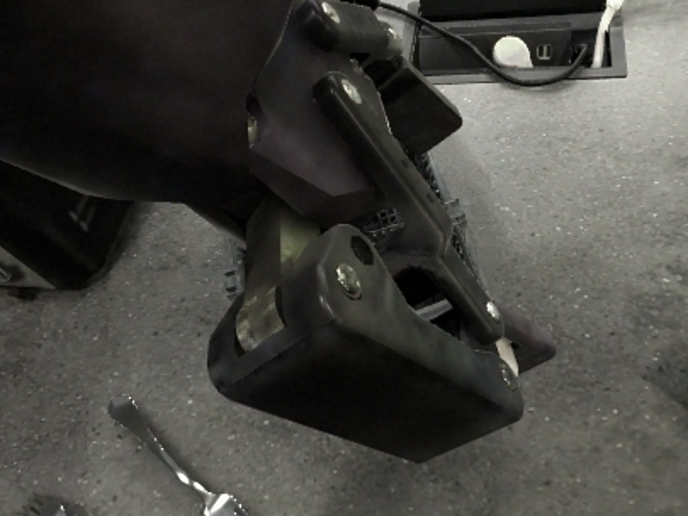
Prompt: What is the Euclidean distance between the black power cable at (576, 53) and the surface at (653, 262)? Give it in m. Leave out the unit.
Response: 0.262

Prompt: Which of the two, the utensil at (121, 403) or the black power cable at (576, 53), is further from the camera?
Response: black power cable

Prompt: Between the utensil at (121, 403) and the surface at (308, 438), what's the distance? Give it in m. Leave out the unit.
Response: 0.160

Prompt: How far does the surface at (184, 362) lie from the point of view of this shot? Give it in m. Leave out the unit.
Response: 0.495

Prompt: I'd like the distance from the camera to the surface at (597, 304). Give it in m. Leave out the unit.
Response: 0.437

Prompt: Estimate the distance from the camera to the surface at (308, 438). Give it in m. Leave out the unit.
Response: 0.435

